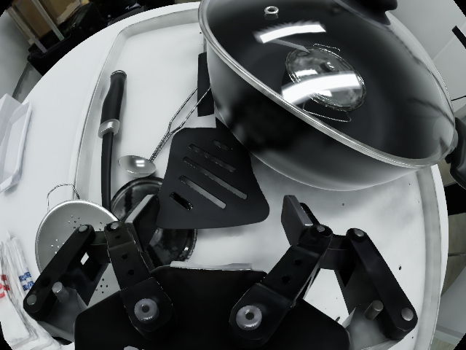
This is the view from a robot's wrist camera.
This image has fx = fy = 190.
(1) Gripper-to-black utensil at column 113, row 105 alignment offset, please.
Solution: left: 12.3 cm, then up: 7.6 cm
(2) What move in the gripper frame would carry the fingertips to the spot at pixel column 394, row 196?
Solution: right: 20.1 cm, then down: 2.0 cm, then forward: 3.0 cm
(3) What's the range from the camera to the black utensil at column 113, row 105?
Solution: 17.5 cm
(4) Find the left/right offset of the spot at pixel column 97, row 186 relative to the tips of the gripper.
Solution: left: 14.1 cm
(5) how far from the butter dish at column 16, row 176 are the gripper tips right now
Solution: 34.5 cm
